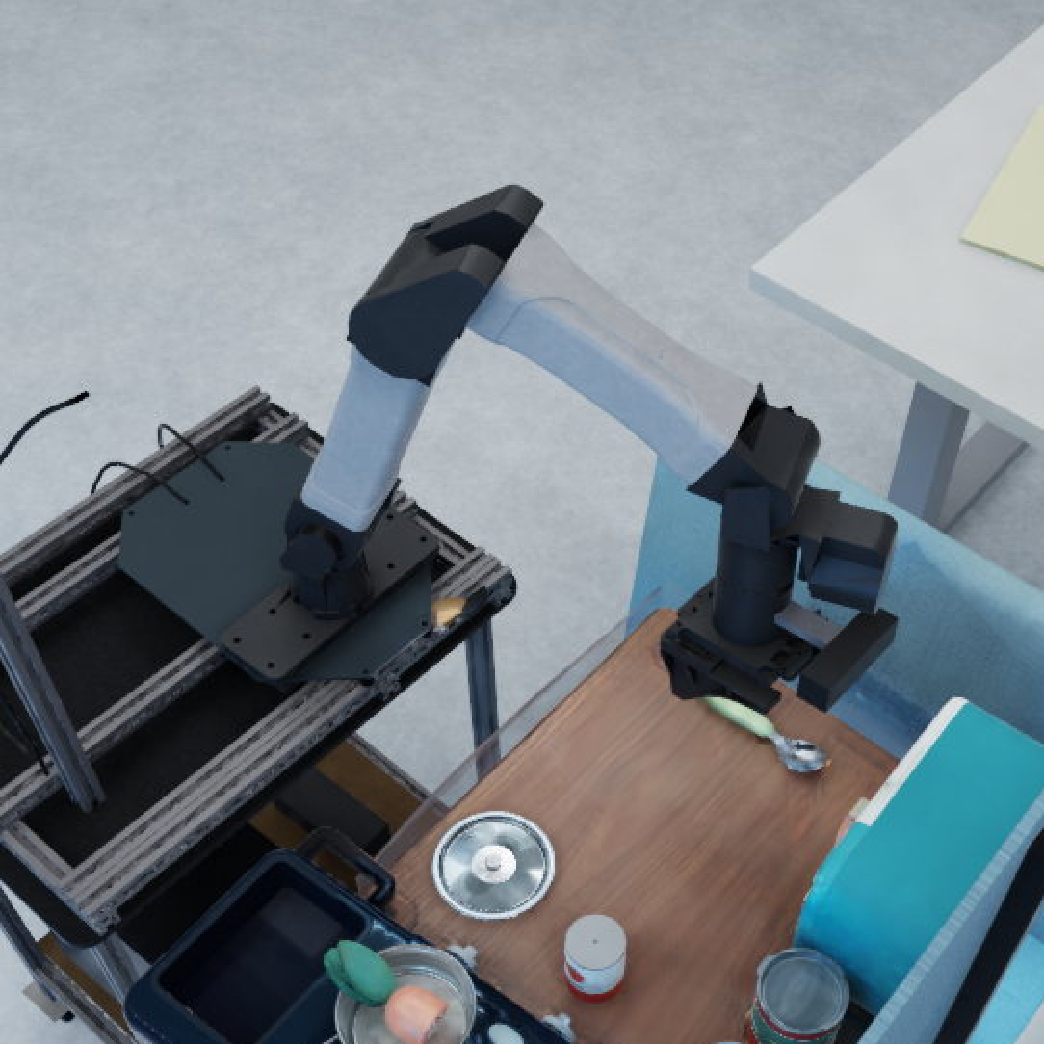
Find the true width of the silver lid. 0.099 m
